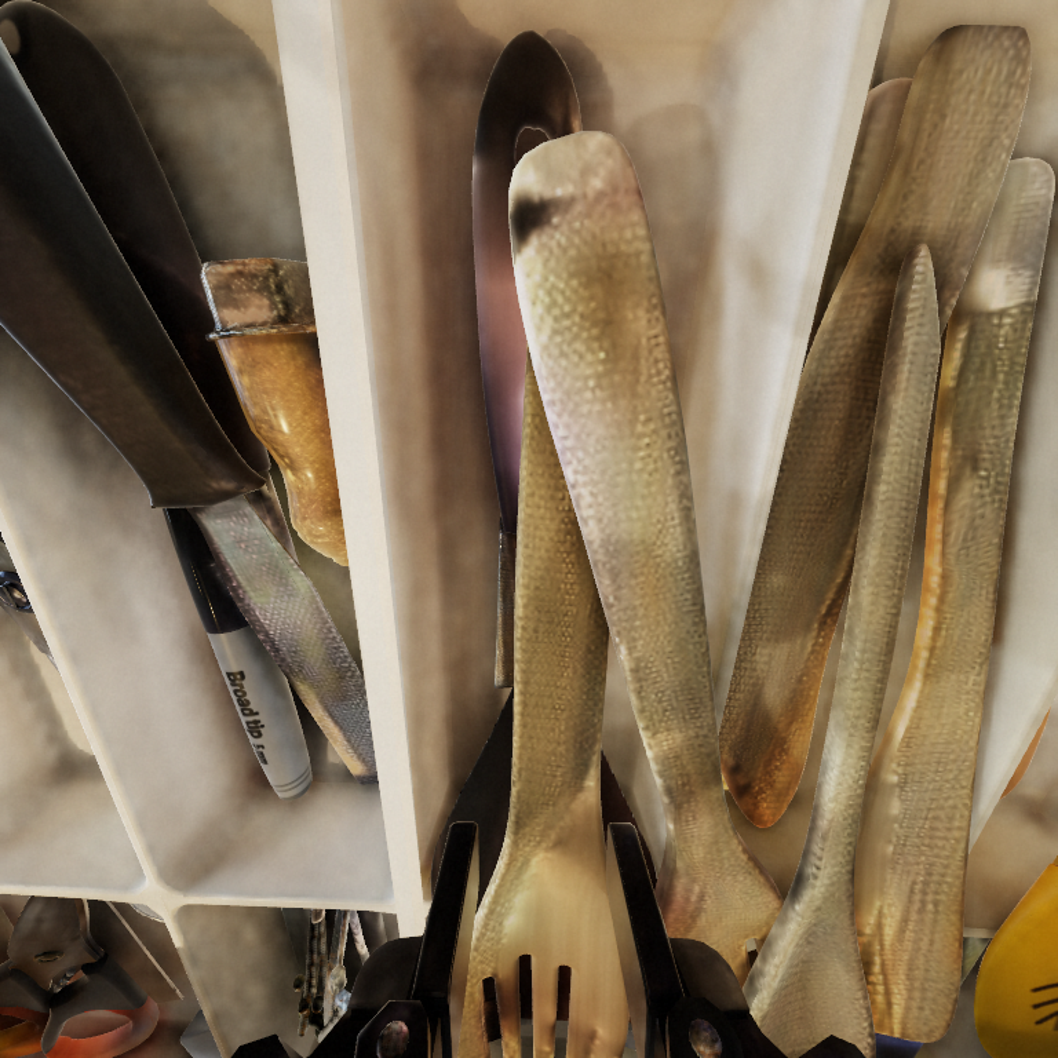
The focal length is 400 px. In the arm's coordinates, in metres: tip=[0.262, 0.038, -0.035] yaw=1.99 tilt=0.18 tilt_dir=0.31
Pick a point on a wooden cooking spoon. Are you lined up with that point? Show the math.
Wooden cooking spoon: at (785, 974)
Spot straight below the gripper: (540, 825)
Offset right in the image ≈ 0.082 m
Offset up in the image ≈ -0.063 m
Image right, in the arm's axes = (cos(yaw), sin(yaw)) = (cos(1.99), sin(1.99)) = (-0.407, 0.913)
Image up, in the arm's axes = (-sin(yaw), cos(yaw)) = (-0.913, -0.407)
Move = offset right * image right + offset up * image up = 0.082 * (-0.407, 0.913) + (-0.063) * (-0.913, -0.407) = (0.024, 0.101) m
Target = tip + move = (0.262, 0.038) + (0.024, 0.101) = (0.286, 0.139) m
Length of the move = sqrt(0.024^2 + 0.101^2) = 0.104 m
Lined up (within 0.02 m)? 0.104 >= 0.02, so no
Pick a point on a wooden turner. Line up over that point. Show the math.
Wooden turner: at (905, 820)
Spot straight below the gripper: (540, 825)
Offset right in the image ≈ 0.119 m
Offset up in the image ≈ -0.013 m
Image right, in the arm's axes = (cos(yaw), sin(yaw)) = (cos(1.99), sin(1.99)) = (-0.407, 0.913)
Image up, in the arm's axes = (-sin(yaw), cos(yaw)) = (-0.913, -0.407)
Move = offset right * image right + offset up * image up = 0.119 * (-0.407, 0.913) + (-0.013) * (-0.913, -0.407) = (-0.037, 0.114) m
Target = tip + move = (0.262, 0.038) + (-0.037, 0.114) = (0.225, 0.152) m
Length of the move = sqrt((-0.037)^2 + 0.114^2) = 0.120 m
Already lined up (within 0.02 m)? 0.120 >= 0.02, so no
